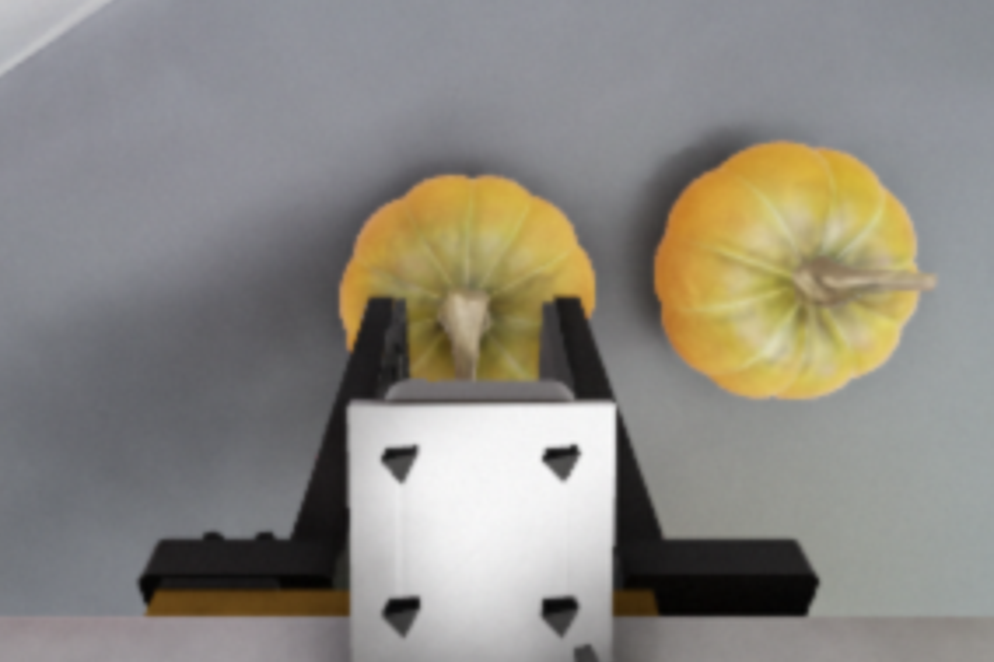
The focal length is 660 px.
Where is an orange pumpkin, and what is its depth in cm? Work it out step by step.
Pixel: (768, 250)
Opposite edges: (728, 158), (841, 384)
Span in pixels = √((841 − 728)² + (384 − 158)²) = 253 px
True span ≈ 7.6 cm
Depth = focal length × true span ÷ span in pixels = 660 × 7.6 ÷ 253 = 19.8 cm
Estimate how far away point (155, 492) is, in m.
0.253
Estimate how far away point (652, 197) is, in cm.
23.9
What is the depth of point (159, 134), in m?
0.236
